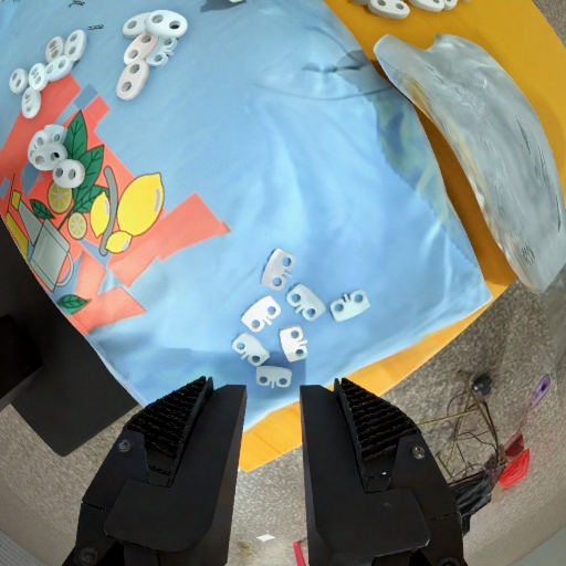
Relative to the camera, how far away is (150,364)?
0.145 m

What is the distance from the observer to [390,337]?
0.447ft

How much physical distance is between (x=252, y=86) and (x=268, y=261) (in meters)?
0.083

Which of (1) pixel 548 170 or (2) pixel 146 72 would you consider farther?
(2) pixel 146 72

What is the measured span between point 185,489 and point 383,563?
52mm

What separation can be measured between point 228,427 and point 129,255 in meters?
0.094

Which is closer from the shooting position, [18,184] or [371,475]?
[371,475]

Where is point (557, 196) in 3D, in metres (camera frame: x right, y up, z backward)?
(0.125, 0.040, -0.085)

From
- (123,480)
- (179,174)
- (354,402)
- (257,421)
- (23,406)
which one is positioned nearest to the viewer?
(123,480)

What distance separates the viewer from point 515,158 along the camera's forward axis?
7.5 centimetres

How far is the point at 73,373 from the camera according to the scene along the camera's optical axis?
0.476 m

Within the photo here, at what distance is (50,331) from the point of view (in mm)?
453

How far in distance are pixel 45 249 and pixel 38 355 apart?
56.0 centimetres

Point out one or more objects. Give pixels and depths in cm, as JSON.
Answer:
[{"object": "small white plastic plate", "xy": [349, 311], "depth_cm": 13.4}, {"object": "translucent plastic bag", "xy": [478, 116], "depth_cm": 7.5}]

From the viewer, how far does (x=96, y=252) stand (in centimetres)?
13.0

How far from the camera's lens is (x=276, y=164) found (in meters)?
0.120

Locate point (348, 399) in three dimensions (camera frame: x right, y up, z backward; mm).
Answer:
(25, -45, -103)

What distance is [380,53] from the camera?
3.32 inches
